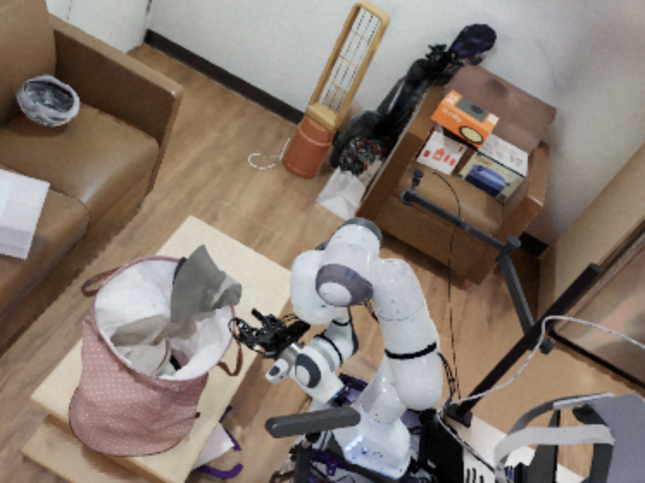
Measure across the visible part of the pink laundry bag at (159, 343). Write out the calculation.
Actual size ≈ 57.5 cm
Endpoints: (148, 455), (169, 257)
Size in pixels = sqrt((169 - 148)^2 + (455 - 257)^2) = 199 px
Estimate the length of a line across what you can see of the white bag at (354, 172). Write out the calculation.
Actual size ≈ 46.6 cm
Endpoints: (333, 211), (372, 141)
Size in pixels = sqrt((372 - 333)^2 + (211 - 141)^2) = 80 px
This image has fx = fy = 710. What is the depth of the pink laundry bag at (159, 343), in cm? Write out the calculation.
Depth = focal length * actual size / size in pixels = 710 * 57.5 / 199 = 205.2 cm
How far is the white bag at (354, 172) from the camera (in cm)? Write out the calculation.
Depth = focal length * actual size / size in pixels = 710 * 46.6 / 80 = 413.6 cm
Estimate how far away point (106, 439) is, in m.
1.952
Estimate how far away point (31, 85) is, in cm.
287.6
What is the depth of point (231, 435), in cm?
252.0
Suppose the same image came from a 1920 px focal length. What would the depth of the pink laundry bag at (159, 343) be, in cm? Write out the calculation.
Depth = focal length * actual size / size in pixels = 1920 * 57.5 / 199 = 554.8 cm
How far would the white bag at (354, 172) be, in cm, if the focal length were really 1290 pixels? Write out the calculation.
Depth = focal length * actual size / size in pixels = 1290 * 46.6 / 80 = 751.4 cm
